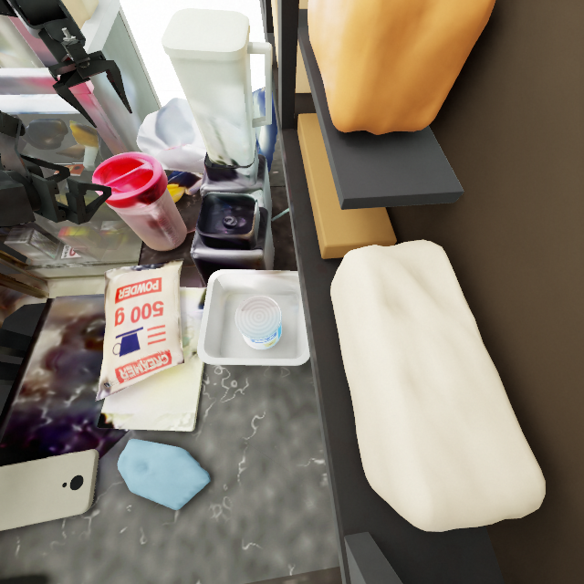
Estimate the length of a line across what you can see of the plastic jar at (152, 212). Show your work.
Real span ~ 14.9 cm
Endpoints: (134, 231), (170, 196)
Apparent span = sqrt((170 - 134)**2 + (231 - 196)**2) = 50 px
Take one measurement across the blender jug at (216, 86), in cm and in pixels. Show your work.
Real span ~ 17.6 cm
Endpoints: (186, 99), (271, 63)
Apparent span = sqrt((271 - 186)**2 + (99 - 63)**2) = 92 px
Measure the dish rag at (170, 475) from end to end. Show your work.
Real span ~ 13.0 cm
Endpoints: (120, 455), (202, 489)
Apparent span = sqrt((202 - 120)**2 + (489 - 455)**2) = 89 px
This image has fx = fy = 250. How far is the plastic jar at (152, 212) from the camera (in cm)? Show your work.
Depth = focal length * real span / apparent span = 250 * 14.9 / 50 = 74.5 cm
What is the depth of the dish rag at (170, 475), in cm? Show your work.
Depth = focal length * real span / apparent span = 250 * 13.0 / 89 = 36.5 cm
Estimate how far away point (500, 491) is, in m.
0.131
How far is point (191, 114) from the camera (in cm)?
75.8
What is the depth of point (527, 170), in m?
0.142
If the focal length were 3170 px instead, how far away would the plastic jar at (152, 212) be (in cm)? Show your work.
Depth = focal length * real span / apparent span = 3170 * 14.9 / 50 = 944.7 cm
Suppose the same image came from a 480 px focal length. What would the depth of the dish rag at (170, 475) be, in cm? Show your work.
Depth = focal length * real span / apparent span = 480 * 13.0 / 89 = 70.1 cm
